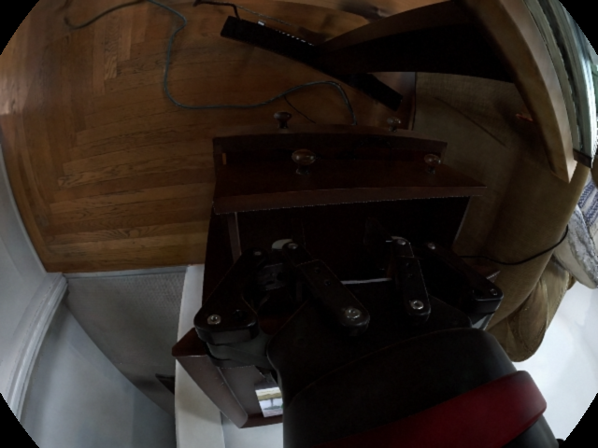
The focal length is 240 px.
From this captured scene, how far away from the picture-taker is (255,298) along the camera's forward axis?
119 mm

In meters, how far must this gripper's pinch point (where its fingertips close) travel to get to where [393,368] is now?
0.139

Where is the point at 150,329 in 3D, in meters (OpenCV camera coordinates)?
(-0.860, 0.616, 1.090)

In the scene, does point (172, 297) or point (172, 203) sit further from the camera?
point (172, 297)

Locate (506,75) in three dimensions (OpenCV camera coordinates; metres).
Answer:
(0.234, -0.168, 0.153)

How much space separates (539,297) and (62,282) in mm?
1949

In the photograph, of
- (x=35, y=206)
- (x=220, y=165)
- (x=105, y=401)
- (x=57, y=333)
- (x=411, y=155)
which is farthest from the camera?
(x=105, y=401)

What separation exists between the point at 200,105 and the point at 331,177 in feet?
2.083

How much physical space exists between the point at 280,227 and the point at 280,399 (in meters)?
0.328

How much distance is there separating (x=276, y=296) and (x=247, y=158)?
237 mm

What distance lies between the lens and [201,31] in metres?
0.519

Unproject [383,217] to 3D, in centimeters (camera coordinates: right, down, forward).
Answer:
(13.8, -1.0, 36.9)

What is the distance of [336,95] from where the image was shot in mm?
746

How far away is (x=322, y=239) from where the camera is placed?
359mm

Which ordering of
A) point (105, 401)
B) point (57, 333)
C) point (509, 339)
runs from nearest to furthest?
point (509, 339), point (57, 333), point (105, 401)

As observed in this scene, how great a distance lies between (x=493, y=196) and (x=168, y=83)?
104.2 cm

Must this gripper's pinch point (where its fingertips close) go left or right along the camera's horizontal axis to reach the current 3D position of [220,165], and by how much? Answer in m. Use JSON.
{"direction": "left", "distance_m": 0.118}

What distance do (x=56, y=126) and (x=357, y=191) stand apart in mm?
1036

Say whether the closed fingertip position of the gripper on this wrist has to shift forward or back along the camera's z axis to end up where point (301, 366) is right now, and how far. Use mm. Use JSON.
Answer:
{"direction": "back", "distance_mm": 112}

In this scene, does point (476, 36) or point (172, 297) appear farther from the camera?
point (172, 297)

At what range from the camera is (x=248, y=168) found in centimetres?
25.7

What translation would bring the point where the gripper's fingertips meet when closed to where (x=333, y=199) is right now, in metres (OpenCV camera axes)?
(0.007, -0.027, 0.044)

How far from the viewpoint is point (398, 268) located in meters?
0.099

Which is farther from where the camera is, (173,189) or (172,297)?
(172,297)

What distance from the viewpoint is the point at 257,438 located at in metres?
0.413

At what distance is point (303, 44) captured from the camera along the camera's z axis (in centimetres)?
53.2

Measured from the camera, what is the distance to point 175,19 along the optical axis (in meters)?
0.467
